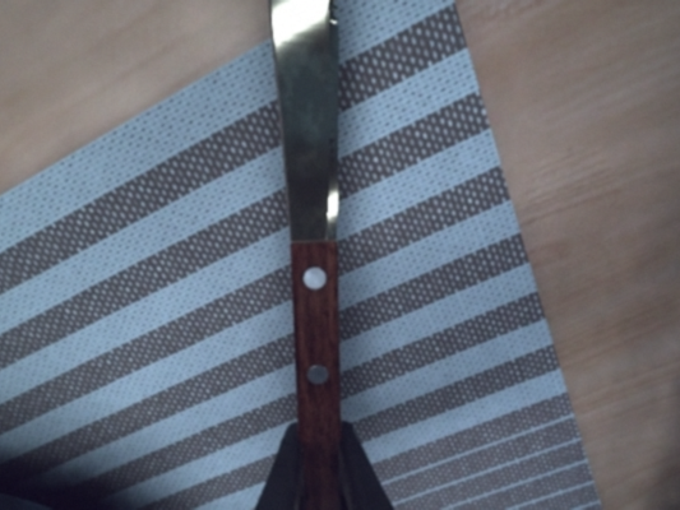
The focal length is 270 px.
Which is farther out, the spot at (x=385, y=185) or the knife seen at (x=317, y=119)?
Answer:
The spot at (x=385, y=185).
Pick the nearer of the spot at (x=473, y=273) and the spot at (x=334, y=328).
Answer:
The spot at (x=334, y=328).
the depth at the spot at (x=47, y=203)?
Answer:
About 72 millimetres.
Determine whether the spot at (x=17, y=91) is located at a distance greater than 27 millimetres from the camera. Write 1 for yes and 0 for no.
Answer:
1
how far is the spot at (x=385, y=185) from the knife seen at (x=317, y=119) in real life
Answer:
About 31 millimetres.
